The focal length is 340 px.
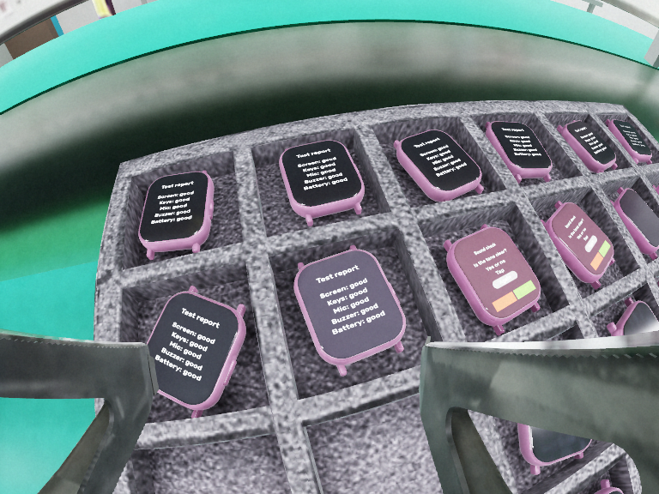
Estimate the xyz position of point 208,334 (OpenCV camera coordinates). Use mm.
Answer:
(-47, 34, 124)

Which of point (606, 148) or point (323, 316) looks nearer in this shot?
point (323, 316)

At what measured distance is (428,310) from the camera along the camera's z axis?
0.444 feet

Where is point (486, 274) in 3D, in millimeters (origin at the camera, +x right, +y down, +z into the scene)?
(70, 12, 141)

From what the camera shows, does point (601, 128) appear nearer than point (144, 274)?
No

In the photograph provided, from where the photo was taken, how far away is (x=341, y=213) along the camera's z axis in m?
0.174

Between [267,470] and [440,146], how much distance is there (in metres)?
0.181

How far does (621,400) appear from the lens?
0.017 m

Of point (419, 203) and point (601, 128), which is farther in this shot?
point (601, 128)

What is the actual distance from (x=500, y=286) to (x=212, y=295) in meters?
0.131

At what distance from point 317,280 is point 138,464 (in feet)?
0.349

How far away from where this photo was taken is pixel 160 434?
0.103 meters

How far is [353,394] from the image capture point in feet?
0.374

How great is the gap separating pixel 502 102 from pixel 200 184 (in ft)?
0.676

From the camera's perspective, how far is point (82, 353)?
0.146 ft

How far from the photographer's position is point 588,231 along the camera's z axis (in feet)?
0.505

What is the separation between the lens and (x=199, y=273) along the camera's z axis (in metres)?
0.140
